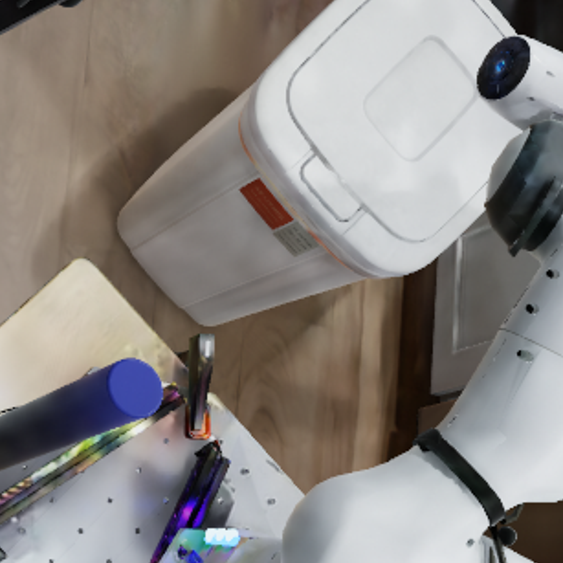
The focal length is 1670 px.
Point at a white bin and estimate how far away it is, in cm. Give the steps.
Pixel: (242, 263)
Edges: (180, 147), (272, 307)
Size in pixels = sqrt((272 - 180)^2 + (307 - 147)^2) = 185 px
Physical size ≈ 26.8 cm
Depth = focal length * physical size / size in pixels = 1670 * 26.8 / 185 = 241.9 cm
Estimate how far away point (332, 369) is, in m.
2.623
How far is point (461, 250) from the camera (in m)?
2.540
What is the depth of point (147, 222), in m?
2.420
